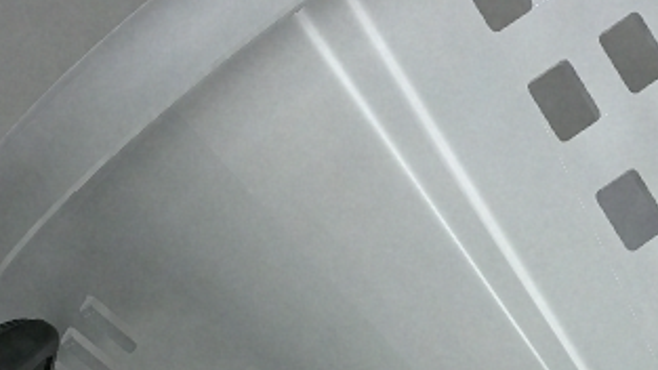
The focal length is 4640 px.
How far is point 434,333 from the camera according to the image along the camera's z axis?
1.593ft

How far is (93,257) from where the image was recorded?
1.639 feet

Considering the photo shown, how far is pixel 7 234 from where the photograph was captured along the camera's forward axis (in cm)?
48.4

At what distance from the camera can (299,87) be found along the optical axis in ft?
1.58

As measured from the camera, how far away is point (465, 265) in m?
0.48

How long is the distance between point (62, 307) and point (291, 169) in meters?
0.04

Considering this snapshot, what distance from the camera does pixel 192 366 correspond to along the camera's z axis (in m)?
0.50

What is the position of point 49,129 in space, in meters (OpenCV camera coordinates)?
(-0.029, -0.006, 0.477)

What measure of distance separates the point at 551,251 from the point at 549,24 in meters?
0.02

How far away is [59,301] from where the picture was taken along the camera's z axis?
513 mm

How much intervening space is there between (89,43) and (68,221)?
14.77 inches

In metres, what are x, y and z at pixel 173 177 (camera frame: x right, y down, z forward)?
(-0.016, -0.001, 0.486)

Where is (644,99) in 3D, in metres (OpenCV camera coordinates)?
(0.034, -0.009, 0.496)

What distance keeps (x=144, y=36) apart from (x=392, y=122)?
29 mm

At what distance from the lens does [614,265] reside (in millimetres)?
491

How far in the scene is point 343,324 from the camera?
0.49m
